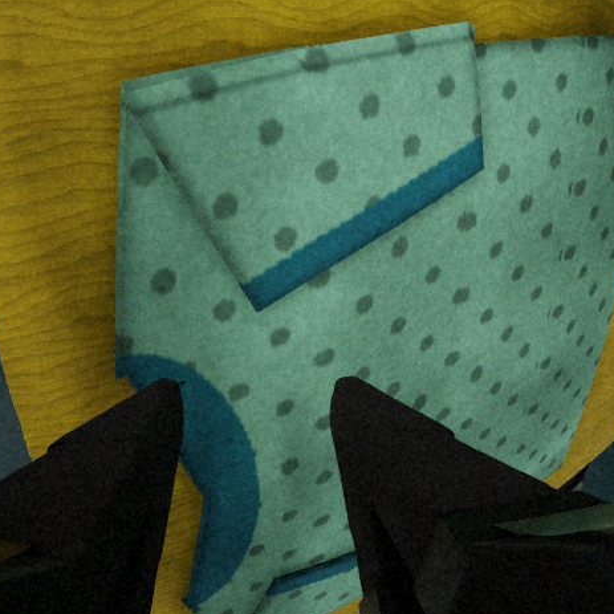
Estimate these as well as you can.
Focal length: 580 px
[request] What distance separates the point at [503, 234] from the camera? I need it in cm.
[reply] 25.4 centimetres
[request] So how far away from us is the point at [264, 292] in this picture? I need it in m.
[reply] 0.190 metres
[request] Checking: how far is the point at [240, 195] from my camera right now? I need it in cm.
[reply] 16.8 centimetres
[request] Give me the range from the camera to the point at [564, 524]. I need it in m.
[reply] 0.051 metres
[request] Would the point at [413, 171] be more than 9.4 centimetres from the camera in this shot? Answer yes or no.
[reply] yes
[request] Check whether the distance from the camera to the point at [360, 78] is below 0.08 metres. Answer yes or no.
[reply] no
